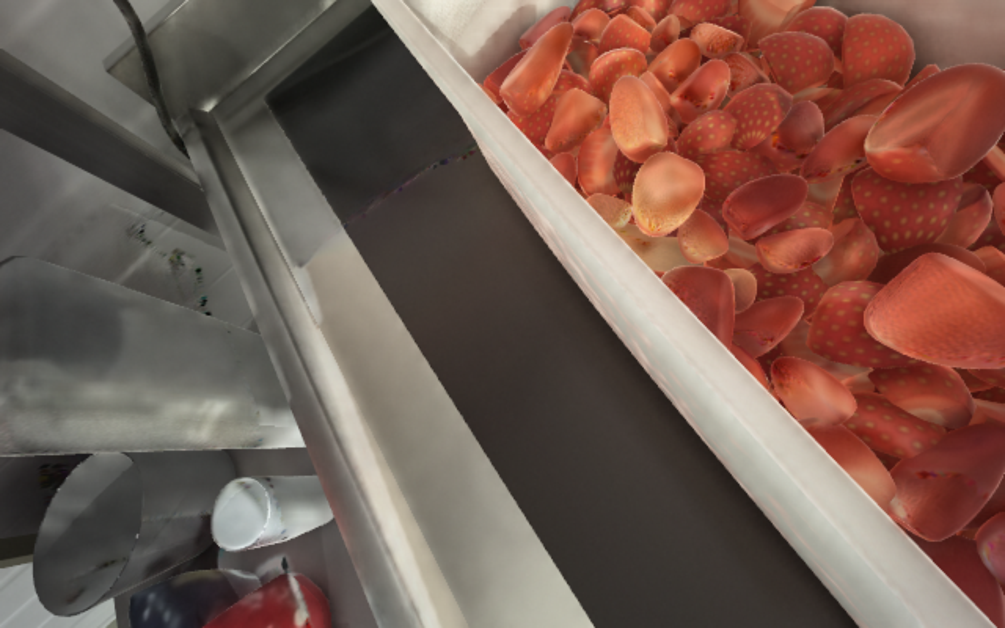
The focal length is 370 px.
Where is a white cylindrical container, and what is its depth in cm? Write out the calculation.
Location: (236, 518)
Opposite edges: (261, 475), (276, 542)
Apparent span = √((276 − 261)² + (542 − 475)²) = 69 px
Physical span ≈ 7.4 cm
Distance from the camera = focal length × physical span / apparent span = 370 × 7.4 / 69 = 39.7 cm
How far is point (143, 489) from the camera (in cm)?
43.9
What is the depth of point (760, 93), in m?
0.132
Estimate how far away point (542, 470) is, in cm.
17.1
